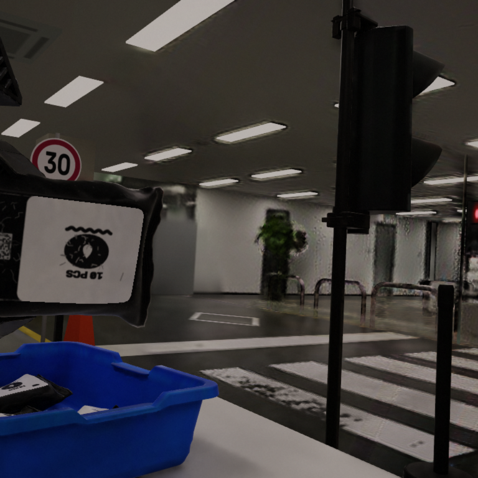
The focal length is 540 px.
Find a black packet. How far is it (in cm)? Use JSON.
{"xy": [79, 231], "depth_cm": 28.4}
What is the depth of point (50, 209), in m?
0.279
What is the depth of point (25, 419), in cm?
39.2
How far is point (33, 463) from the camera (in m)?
0.414
